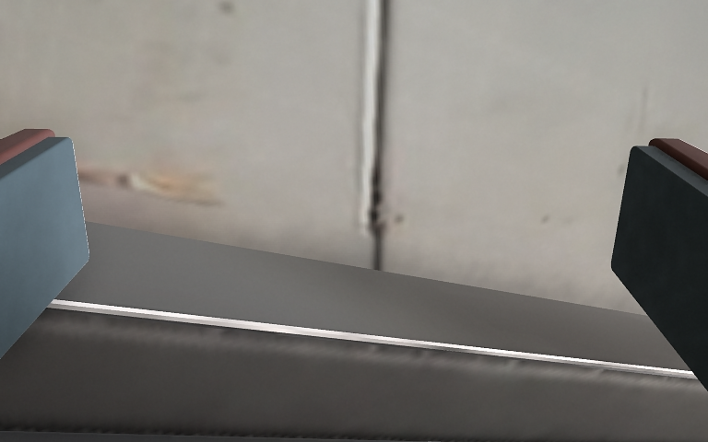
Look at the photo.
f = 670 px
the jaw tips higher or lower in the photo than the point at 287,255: higher
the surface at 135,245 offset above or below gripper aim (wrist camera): down 17 millimeters
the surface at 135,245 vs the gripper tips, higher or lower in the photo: lower
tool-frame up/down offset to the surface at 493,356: down 41 millimeters
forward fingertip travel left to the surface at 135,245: 9 millimeters
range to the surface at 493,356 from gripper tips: 51 millimeters
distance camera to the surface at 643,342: 179 millimeters
